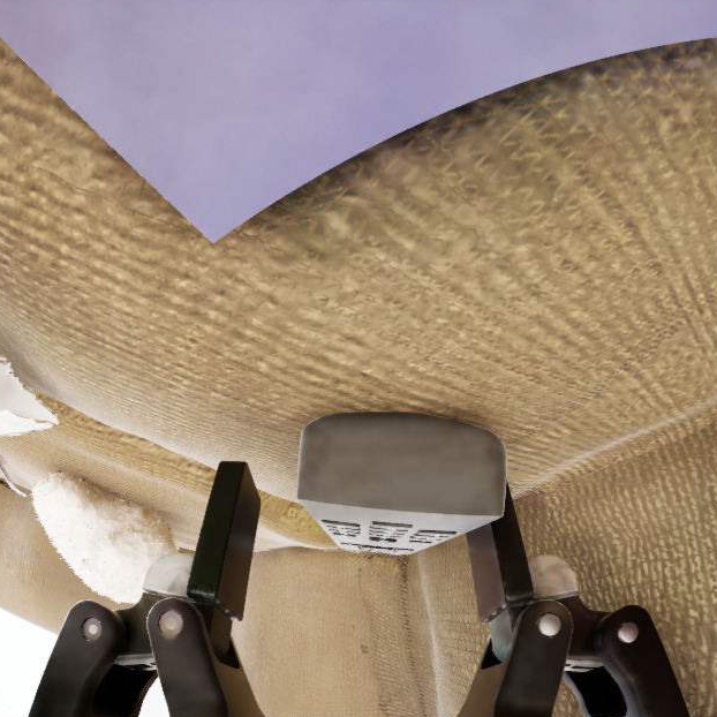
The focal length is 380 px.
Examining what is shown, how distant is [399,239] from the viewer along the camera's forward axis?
0.05 metres

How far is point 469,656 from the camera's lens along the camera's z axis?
5.06 inches

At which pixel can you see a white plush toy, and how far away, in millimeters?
[110, 555], 184 millimeters

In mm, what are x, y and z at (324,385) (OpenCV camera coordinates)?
(-7, 5, 73)

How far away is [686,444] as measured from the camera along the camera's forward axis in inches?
3.50

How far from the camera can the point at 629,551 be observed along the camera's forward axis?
88mm

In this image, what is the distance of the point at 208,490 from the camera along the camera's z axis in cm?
20.7

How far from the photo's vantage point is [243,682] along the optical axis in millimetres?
61

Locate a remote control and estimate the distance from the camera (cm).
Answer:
(429, 465), 7.5 cm

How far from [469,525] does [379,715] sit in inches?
9.53

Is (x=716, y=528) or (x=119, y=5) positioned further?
(x=716, y=528)

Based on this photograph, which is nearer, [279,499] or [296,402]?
[296,402]

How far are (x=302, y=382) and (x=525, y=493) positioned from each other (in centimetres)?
11.5

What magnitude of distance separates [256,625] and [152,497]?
18.8 centimetres

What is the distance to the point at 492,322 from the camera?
2.36 inches

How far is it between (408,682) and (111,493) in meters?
0.25

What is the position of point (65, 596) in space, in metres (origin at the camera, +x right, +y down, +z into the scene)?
(-0.513, 0.413, 0.437)

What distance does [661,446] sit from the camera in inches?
3.85
